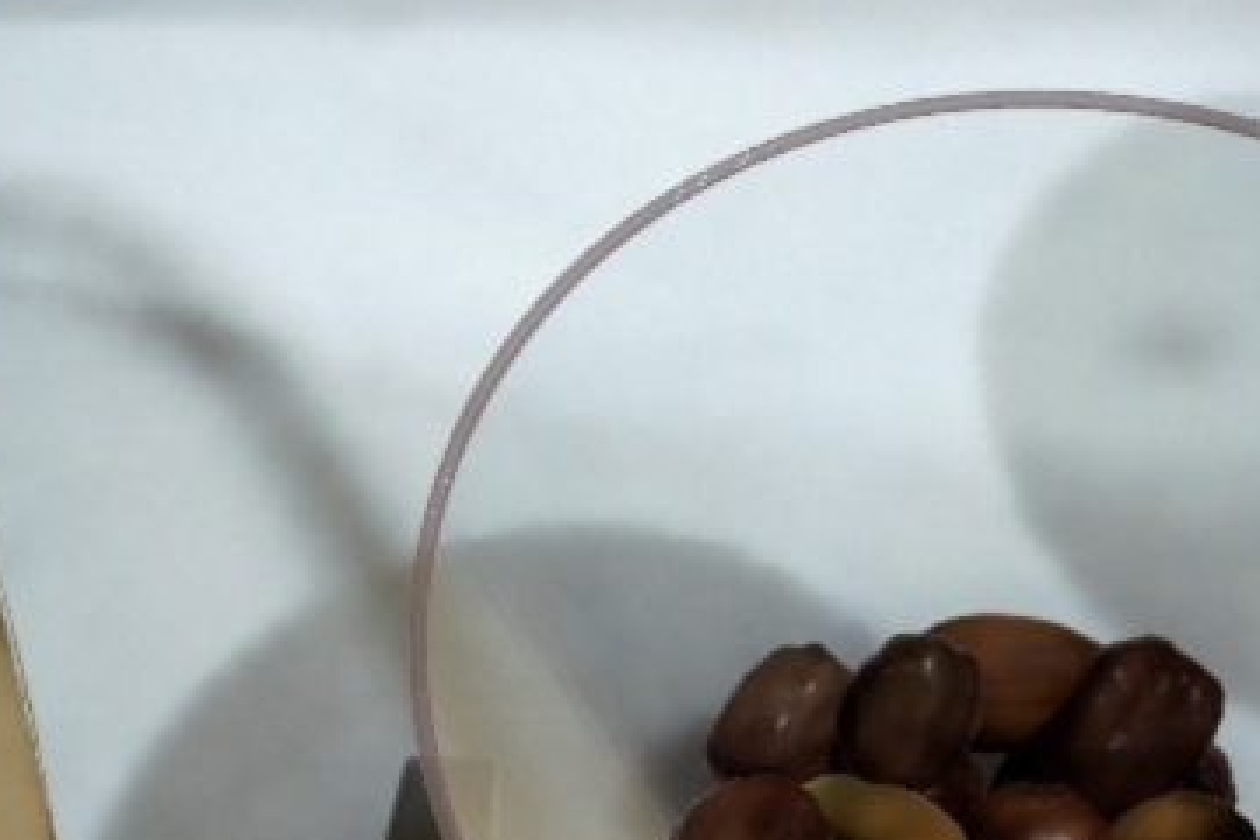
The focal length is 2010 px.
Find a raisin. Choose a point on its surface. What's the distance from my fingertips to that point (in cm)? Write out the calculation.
Where the fingertips would meet: pixel (955, 824), depth ≈ 17.5 cm
Raisin: pixel (775, 694), depth ≈ 17.7 cm
Forward = object depth - fingertip depth = 17.7 - 17.5 = 0.2 cm
Right of the fingertips ≈ -1.6 cm
Down from the fingertips ≈ -1.1 cm
Distance = sqrt(forward^2 + right^2 + down^2) = sqrt(0.2^2 + (-1.6)^2 + (-1.1)^2) = 2.0 cm
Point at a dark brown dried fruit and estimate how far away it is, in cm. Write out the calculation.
Position in the image: (1142, 754)
Edge pixels: (1085, 799), (1186, 655)
Apparent span = sqrt((1186 - 1085)^2 + (799 - 655)^2) = 176 px
Physical span ≈ 1.6 cm
Distance from the camera = focal length * physical span / apparent span = 2010 * 1.6 / 176 = 18.3 cm
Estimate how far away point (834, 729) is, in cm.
18.0
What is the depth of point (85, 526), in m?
0.203
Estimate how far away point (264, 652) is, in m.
0.198
